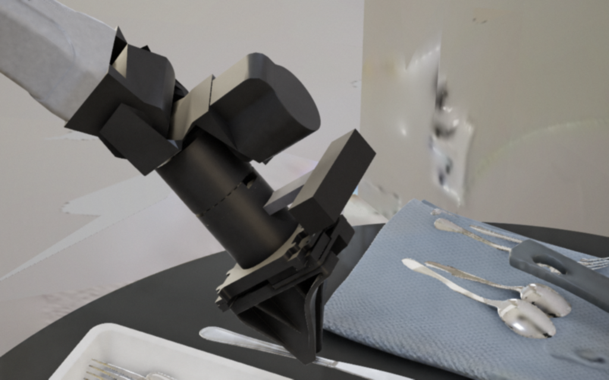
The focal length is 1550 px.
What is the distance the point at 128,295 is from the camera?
4.898 ft

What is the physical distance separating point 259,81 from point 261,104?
0.061 feet

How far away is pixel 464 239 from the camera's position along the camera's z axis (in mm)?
1545

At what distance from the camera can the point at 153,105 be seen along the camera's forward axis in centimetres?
108.5

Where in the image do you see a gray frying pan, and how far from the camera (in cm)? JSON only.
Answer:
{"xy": [523, 260], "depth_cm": 138.6}

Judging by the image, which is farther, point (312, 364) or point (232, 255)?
point (312, 364)

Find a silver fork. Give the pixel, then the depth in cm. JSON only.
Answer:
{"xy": [476, 228], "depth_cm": 156.0}

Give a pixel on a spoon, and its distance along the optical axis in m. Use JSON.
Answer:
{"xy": [551, 309], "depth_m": 1.450}

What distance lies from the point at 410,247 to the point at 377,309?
0.102 m

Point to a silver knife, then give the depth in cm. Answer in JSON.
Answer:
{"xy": [223, 338], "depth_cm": 124.4}

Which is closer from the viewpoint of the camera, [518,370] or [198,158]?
[198,158]

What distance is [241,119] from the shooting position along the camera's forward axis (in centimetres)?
110.6

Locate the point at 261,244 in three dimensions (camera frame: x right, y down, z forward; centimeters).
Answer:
(-3.1, 4.1, 114.4)

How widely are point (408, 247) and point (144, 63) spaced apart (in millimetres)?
495

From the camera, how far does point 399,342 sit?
141.7cm

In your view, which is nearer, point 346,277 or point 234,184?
point 234,184

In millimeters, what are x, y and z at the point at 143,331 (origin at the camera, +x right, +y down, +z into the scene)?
(-151, 132, 1451)

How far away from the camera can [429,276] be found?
4.912ft

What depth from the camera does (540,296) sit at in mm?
1456

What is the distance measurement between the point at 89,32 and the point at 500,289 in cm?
55.8

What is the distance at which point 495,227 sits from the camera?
1571 mm
